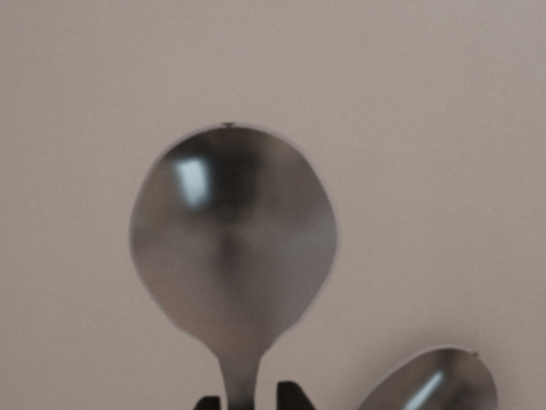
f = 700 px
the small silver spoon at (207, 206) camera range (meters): 0.11
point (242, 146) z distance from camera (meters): 0.11
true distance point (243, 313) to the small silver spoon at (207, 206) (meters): 0.02
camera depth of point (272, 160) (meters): 0.11
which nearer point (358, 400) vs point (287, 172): point (287, 172)
